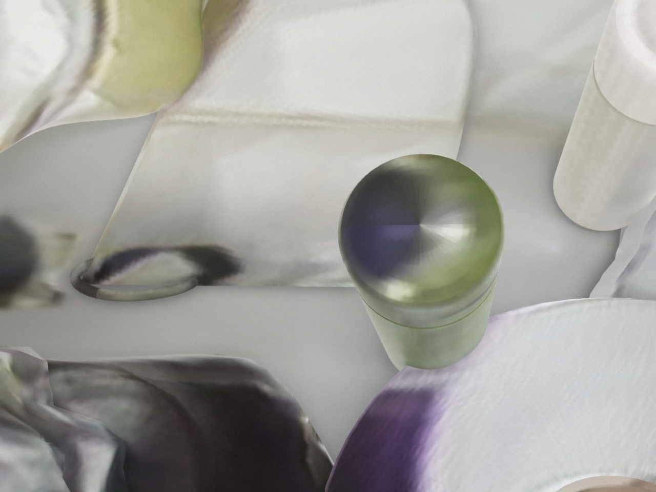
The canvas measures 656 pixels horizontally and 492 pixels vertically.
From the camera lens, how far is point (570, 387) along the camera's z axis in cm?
36.7

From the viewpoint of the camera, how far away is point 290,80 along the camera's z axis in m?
0.53

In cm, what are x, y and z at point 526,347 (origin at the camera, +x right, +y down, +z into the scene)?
(10.7, 5.4, 38.9)

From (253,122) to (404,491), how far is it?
0.29 metres

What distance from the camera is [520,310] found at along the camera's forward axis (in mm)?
405

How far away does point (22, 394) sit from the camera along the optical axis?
0.34 metres

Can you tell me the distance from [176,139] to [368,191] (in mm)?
290

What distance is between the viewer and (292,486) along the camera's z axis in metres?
0.38

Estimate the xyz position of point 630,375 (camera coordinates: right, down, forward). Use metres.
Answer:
(0.150, 0.064, 0.361)

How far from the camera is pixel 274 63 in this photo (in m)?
0.54

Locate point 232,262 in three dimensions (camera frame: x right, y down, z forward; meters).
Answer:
(-0.065, 0.011, 0.496)

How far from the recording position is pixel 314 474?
1.261 ft

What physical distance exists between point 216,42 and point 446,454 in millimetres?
355

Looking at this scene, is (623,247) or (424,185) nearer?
(424,185)

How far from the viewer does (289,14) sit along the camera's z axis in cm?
55.3

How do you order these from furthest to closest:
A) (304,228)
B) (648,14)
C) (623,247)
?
(304,228) → (623,247) → (648,14)

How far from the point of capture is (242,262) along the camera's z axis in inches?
19.49

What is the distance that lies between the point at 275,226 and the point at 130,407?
0.18m

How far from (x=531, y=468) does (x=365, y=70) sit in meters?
0.30

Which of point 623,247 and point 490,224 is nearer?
point 490,224

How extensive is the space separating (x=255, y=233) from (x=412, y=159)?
0.23 metres

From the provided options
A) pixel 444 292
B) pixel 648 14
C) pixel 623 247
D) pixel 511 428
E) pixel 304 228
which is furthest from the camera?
pixel 304 228

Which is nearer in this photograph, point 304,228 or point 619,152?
point 619,152
